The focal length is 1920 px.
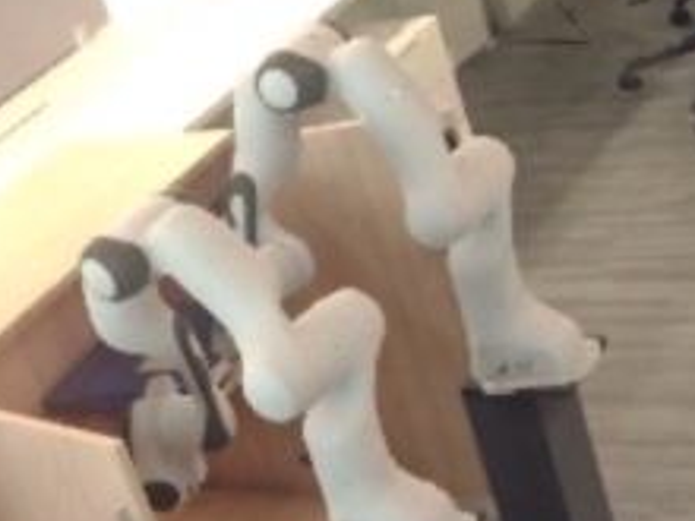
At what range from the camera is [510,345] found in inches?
124.59

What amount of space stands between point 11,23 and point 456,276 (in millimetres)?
1876

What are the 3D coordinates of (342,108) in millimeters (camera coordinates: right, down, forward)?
(-11, -357, 4538)

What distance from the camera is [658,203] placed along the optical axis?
483.8 centimetres

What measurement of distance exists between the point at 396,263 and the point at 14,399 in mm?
759

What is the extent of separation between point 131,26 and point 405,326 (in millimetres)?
1625

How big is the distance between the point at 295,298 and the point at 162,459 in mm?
640

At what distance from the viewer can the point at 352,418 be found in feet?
9.08

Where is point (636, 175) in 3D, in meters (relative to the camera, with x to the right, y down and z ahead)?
(0.757, -0.223, 5.030)

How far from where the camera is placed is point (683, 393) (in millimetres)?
3989

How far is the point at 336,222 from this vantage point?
3.55 metres

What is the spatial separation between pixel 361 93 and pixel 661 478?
112.8 cm

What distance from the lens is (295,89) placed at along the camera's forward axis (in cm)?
305.4

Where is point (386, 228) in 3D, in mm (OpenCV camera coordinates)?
(73, -58, 3526)

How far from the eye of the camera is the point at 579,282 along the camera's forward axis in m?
4.58

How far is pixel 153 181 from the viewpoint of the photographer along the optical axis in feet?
11.22

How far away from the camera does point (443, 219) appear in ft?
9.91
